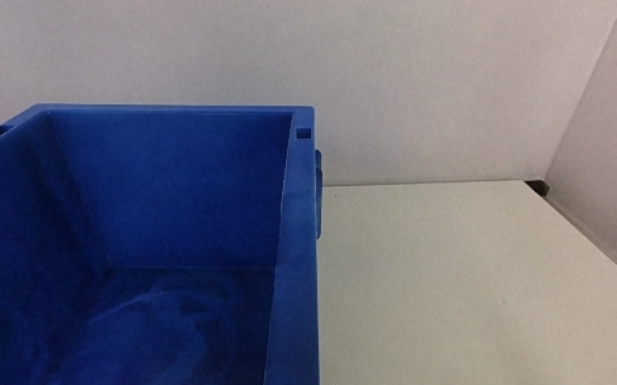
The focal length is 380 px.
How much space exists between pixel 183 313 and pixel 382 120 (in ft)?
1.006

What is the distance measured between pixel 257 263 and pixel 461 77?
12.35 inches

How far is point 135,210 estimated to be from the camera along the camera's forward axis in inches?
9.12

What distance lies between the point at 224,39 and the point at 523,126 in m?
0.360

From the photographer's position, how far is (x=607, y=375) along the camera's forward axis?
0.862ft

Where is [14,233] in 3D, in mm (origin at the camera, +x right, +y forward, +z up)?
(-135, 174, -19)

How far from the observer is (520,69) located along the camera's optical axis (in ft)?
1.389

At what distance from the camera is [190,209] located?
0.231 m

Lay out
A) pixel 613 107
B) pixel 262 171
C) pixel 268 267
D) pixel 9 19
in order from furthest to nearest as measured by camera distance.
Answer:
pixel 613 107, pixel 9 19, pixel 268 267, pixel 262 171

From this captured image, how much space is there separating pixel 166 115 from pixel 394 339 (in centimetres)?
22.3

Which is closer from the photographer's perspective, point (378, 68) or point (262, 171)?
point (262, 171)

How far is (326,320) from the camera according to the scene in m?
0.296

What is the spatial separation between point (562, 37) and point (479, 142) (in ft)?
0.440

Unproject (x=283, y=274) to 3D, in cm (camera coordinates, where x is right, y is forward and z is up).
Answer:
(-0.6, 10.0, -2.2)

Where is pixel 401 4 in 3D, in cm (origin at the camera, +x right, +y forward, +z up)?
(9.0, 37.2, 18.1)

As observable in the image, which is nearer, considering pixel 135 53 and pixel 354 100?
pixel 135 53

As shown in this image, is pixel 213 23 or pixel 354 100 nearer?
pixel 213 23

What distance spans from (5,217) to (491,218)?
425 millimetres

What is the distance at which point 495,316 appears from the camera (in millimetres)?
304

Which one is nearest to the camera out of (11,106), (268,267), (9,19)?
(268,267)

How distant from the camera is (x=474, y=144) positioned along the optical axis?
468 mm

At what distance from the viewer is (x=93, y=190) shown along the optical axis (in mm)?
224

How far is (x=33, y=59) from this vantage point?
14.17 inches
